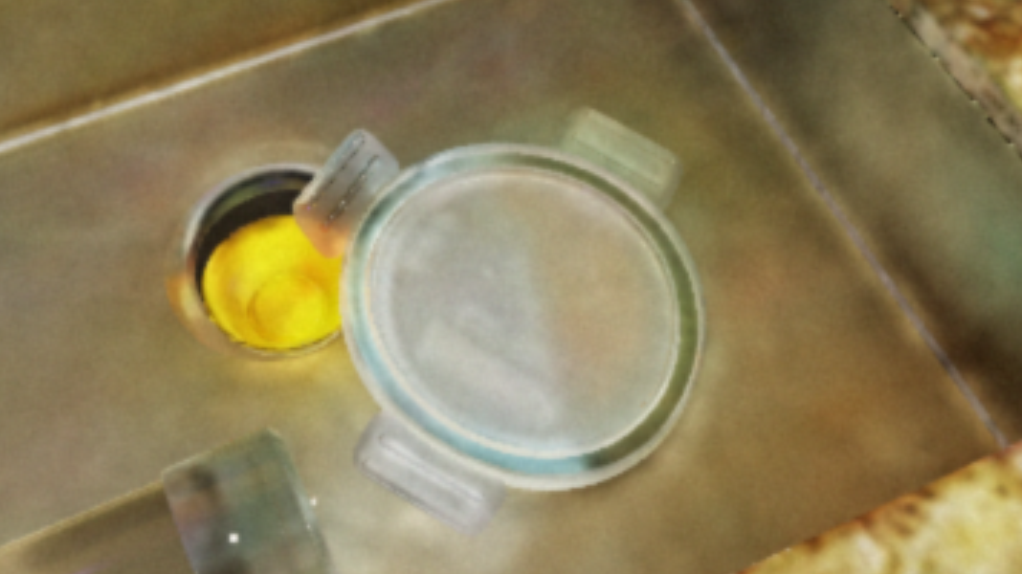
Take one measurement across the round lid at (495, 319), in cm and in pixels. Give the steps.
Real size ≈ 16.4 cm
Edges: (348, 344), (702, 284)
Size in the image = sqrt((702 - 348)^2 + (344 - 284)^2) = 359 px
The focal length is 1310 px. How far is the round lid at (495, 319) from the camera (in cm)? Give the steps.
Distance = focal length * real size / size in the image = 1310 * 16.4 / 359 = 59.8 cm
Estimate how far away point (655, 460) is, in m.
0.552
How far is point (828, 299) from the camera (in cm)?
59.5
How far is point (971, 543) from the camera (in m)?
0.377
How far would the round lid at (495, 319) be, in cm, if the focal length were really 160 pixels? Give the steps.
Distance = focal length * real size / size in the image = 160 * 16.4 / 359 = 7.3 cm
